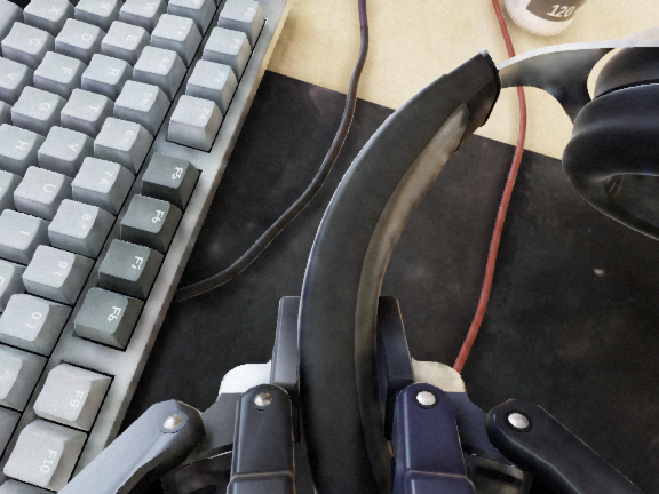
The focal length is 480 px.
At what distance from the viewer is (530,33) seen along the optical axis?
29.3cm

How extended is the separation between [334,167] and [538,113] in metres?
0.125

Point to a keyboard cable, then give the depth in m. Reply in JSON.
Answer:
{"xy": [177, 293], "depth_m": 0.192}

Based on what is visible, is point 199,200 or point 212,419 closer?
point 212,419

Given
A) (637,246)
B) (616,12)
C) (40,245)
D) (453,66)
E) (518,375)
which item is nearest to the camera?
(40,245)

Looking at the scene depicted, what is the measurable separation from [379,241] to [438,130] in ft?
0.121

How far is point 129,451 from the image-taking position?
9.4cm

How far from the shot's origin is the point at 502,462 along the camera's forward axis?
101 mm

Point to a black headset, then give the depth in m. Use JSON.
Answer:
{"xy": [627, 145], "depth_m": 0.139}

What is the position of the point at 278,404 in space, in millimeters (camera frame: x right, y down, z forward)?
(-11, 34, 105)

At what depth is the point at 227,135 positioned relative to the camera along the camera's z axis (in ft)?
0.675

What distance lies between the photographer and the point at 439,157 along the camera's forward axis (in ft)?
0.468

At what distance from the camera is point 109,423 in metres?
0.162

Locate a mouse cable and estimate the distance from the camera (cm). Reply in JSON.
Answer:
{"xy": [487, 280], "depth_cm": 22.9}

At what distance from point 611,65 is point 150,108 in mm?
168

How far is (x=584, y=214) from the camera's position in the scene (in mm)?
252

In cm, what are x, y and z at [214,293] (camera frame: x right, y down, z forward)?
(-5.0, 2.0, 20.9)

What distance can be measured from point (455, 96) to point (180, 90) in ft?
0.418

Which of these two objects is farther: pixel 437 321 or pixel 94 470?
pixel 437 321

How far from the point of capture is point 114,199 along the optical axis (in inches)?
7.27
